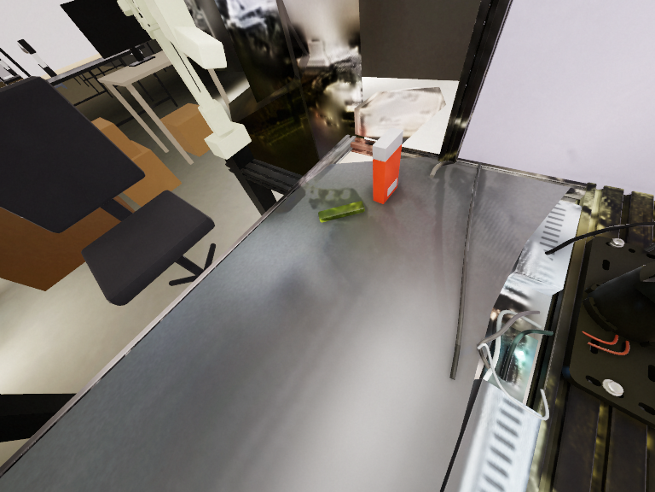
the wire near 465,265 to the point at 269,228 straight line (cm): 33.1
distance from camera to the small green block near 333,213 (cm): 37.9
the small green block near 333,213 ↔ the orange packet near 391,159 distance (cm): 12.9
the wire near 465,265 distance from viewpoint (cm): 28.7
